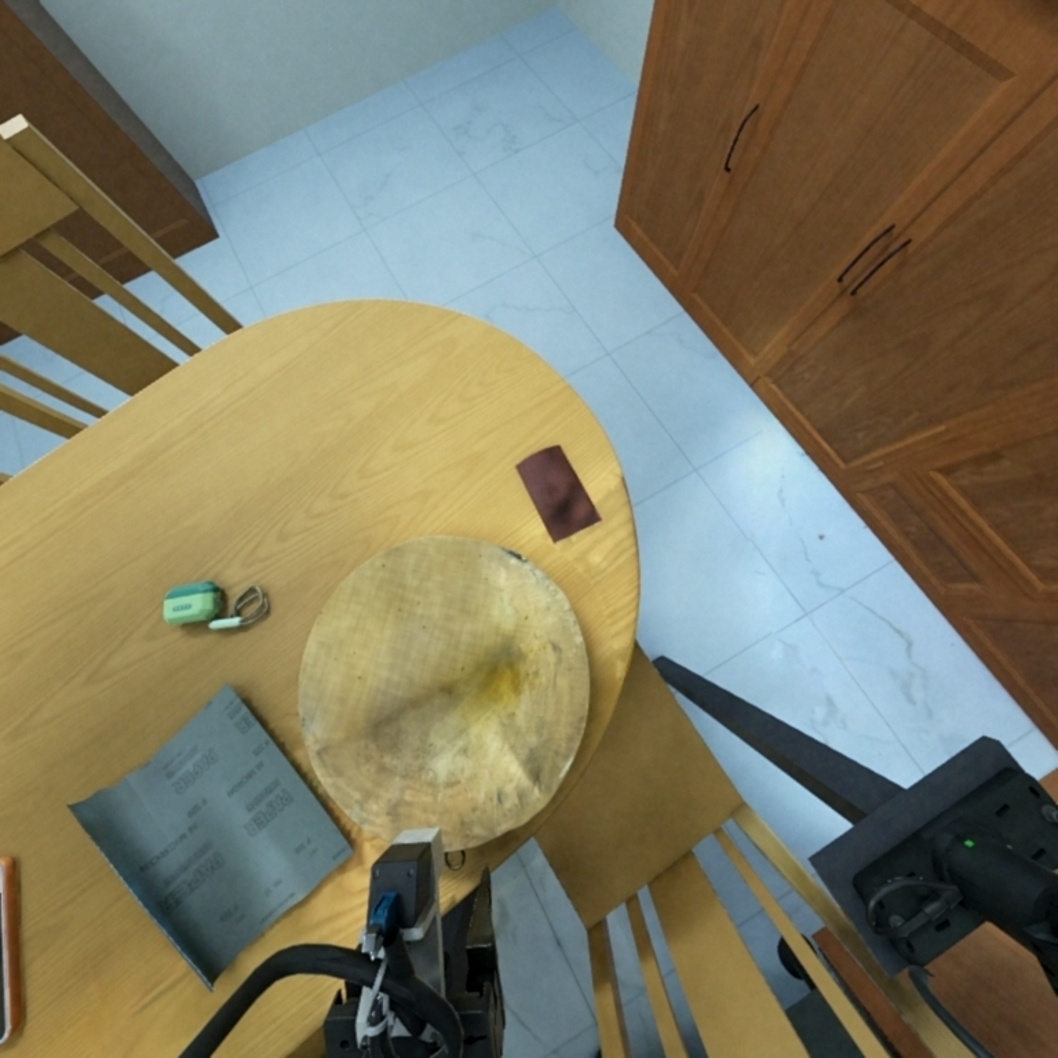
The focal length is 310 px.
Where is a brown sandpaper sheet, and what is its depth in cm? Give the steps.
Pixel: (557, 504)
Endpoints: (537, 450), (578, 532)
Span in pixels = sqrt((578 - 537)^2 + (532 - 450)^2) = 92 px
Actual span ≈ 11.7 cm
Depth = focal length * actual span / span in pixels = 310 * 11.7 / 92 = 39.4 cm
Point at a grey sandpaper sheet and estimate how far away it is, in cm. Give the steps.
Pixel: (203, 805)
Endpoints: (154, 755), (278, 916)
Span in pixels = sqrt((278 - 154)^2 + (916 - 755)^2) = 203 px
Actual span ≈ 22.8 cm
Depth = focal length * actual span / span in pixels = 310 * 22.8 / 203 = 34.8 cm
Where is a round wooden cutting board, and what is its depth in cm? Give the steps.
Pixel: (431, 664)
Endpoints: (309, 636), (577, 750)
Span in pixels = sqrt((577 - 309)^2 + (750 - 636)^2) = 291 px
Actual span ≈ 30.2 cm
Depth = focal length * actual span / span in pixels = 310 * 30.2 / 291 = 32.2 cm
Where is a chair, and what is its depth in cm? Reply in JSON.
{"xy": [94, 338], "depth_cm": 53.3}
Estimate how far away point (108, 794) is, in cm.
34.6
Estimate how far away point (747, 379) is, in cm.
122.8
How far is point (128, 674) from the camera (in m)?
0.390
